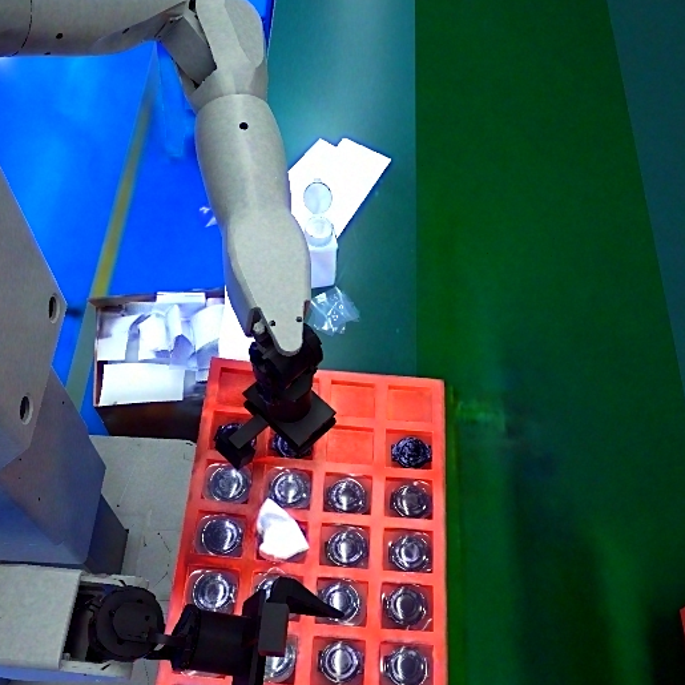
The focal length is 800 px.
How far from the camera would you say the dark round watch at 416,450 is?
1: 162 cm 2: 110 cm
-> 2
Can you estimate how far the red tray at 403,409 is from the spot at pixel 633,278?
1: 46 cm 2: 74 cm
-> 1
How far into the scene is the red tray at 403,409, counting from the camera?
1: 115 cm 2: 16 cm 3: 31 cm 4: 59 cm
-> 1
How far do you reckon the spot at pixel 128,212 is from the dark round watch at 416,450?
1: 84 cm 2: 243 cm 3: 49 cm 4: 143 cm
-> 4
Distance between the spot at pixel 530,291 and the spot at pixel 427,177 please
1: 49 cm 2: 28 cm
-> 2
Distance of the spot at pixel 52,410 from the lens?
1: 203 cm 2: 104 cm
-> 2
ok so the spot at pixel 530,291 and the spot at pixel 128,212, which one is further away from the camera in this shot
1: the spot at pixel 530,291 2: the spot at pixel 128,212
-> 2
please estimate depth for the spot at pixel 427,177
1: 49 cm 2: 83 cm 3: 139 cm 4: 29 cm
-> 3
